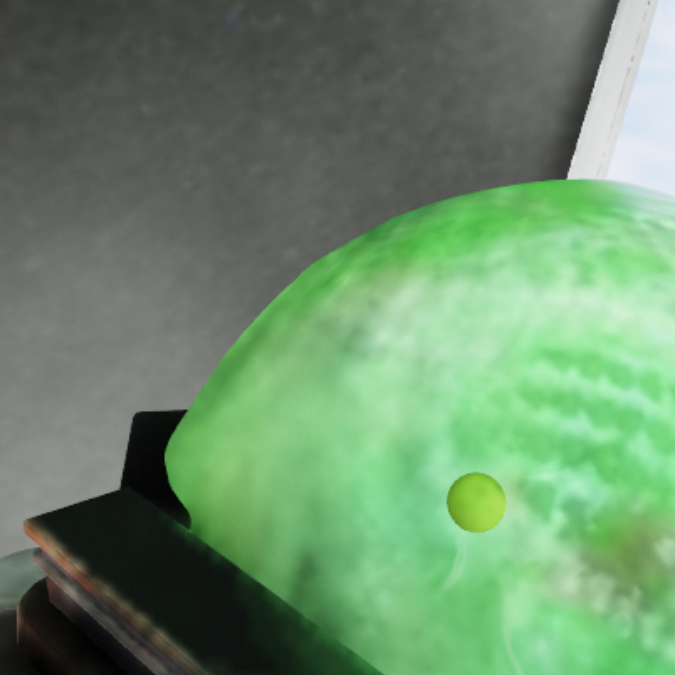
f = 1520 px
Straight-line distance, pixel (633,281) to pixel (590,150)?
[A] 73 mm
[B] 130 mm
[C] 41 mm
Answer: [B] 130 mm
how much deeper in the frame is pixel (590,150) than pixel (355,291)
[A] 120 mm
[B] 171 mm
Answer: [A] 120 mm
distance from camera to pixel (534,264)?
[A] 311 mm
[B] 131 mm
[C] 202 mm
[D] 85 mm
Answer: [B] 131 mm
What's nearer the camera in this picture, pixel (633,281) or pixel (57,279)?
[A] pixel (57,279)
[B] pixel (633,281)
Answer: [B] pixel (633,281)
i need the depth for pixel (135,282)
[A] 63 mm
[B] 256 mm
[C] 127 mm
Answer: [B] 256 mm
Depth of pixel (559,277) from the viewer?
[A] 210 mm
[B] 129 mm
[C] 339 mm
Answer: [B] 129 mm
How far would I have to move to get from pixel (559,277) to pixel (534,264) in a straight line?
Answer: 3 mm
